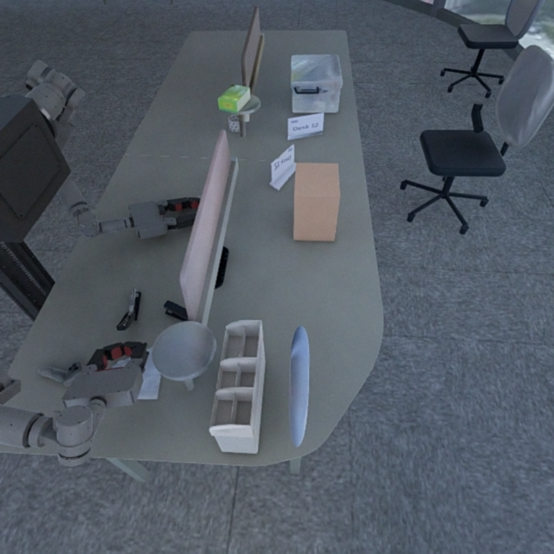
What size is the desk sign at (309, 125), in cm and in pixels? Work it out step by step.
Real size ≈ 19.0 cm
Edges: (288, 129), (322, 123)
Size in pixels = √((322 − 288)² + (129 − 123)²) = 35 px
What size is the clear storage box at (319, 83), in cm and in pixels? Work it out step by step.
Real size ≈ 27.5 cm
Edges: (290, 83), (342, 83)
Size in pixels = 342 − 290 = 52 px
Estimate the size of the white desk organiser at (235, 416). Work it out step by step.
Real size ≈ 35.2 cm
Edges: (232, 451), (243, 320)
Size in pixels = √((243 − 232)² + (451 − 320)²) = 131 px
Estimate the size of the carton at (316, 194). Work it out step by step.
Real size ≈ 29.9 cm
Edges: (316, 240), (317, 163)
Size in pixels = √((317 − 316)² + (240 − 163)²) = 77 px
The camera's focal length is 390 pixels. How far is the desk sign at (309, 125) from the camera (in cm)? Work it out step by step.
Distance = focal length × real size / size in pixels = 390 × 19.0 / 35 = 211.7 cm
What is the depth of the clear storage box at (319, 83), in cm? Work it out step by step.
Distance = focal length × real size / size in pixels = 390 × 27.5 / 52 = 206.2 cm
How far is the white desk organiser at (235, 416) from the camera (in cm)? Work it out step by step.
Distance = focal length × real size / size in pixels = 390 × 35.2 / 131 = 104.8 cm
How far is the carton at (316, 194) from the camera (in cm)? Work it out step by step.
Distance = focal length × real size / size in pixels = 390 × 29.9 / 77 = 151.4 cm
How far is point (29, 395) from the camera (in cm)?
119.2
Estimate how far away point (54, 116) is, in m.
1.211
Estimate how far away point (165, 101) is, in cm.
232.2
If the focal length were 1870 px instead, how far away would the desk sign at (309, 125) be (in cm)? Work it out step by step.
Distance = focal length × real size / size in pixels = 1870 × 19.0 / 35 = 1015.1 cm
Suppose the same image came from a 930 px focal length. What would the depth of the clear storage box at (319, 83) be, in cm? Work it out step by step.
Distance = focal length × real size / size in pixels = 930 × 27.5 / 52 = 491.8 cm
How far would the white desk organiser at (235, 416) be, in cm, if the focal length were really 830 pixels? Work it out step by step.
Distance = focal length × real size / size in pixels = 830 × 35.2 / 131 = 223.0 cm
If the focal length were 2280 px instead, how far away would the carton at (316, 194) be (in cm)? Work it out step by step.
Distance = focal length × real size / size in pixels = 2280 × 29.9 / 77 = 885.4 cm
